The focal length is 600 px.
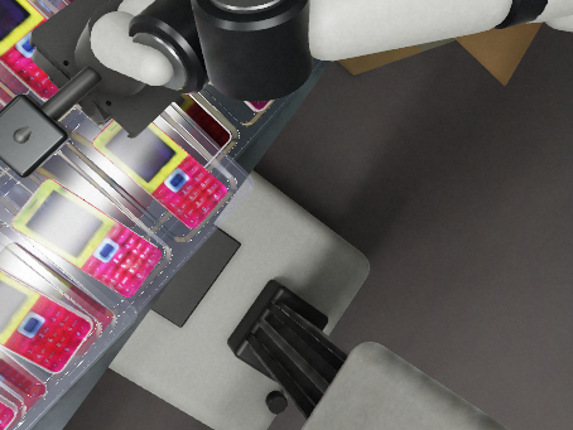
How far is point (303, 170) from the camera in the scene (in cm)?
145.5

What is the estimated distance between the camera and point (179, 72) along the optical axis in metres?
0.358

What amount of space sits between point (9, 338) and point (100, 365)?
0.113m

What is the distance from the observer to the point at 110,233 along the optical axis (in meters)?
0.550

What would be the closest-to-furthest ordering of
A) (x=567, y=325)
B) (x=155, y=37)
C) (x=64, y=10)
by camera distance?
1. (x=155, y=37)
2. (x=64, y=10)
3. (x=567, y=325)

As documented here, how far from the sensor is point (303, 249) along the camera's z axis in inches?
49.51

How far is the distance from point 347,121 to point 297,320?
61.8 cm

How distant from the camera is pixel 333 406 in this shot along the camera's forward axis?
1.759 ft

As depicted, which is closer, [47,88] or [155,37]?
[155,37]

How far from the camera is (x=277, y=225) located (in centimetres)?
123.7

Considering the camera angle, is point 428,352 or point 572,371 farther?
point 572,371

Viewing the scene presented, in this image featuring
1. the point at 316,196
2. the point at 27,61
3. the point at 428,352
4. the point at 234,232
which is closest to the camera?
the point at 27,61

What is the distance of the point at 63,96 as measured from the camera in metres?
0.410

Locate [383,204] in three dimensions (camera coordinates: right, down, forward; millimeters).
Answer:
(250, -27, 1524)

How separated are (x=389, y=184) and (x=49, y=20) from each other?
46.33 inches

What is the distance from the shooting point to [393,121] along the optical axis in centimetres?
151.3

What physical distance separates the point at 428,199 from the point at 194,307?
0.699 metres

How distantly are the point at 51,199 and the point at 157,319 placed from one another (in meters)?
0.686

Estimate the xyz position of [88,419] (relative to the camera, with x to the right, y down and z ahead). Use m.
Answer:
(-0.426, 0.441, 1.367)

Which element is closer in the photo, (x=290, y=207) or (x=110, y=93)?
(x=110, y=93)

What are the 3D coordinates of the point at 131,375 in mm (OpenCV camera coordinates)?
(-293, 304, 1189)

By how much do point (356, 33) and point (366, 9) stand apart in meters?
0.014

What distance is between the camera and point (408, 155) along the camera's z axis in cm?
153.3
